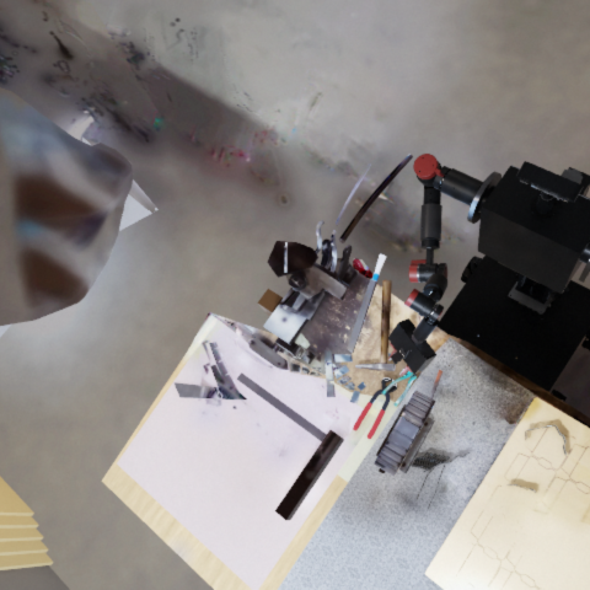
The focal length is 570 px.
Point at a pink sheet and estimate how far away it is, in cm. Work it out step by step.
Location: (237, 482)
Edges: (186, 528), (292, 372)
Size in pixels = √((292 − 186)² + (528 − 372)²) = 189 px
Real size ≈ 62.8 cm
Depth = focal length × real size / size in pixels = 570 × 62.8 / 189 = 189.4 cm
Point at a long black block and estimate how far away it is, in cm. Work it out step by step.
Location: (310, 478)
Edges: (281, 517), (337, 434)
Size in pixels = √((337 − 281)² + (517 − 434)²) = 100 px
Real size ≈ 30.6 cm
Depth = focal length × real size / size in pixels = 570 × 30.6 / 100 = 174.4 cm
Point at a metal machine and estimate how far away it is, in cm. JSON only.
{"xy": [326, 306], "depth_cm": 206.3}
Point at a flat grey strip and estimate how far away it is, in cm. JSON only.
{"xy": [314, 433], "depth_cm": 191.0}
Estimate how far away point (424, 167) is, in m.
1.764
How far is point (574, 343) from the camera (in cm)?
248.2
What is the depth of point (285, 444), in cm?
192.2
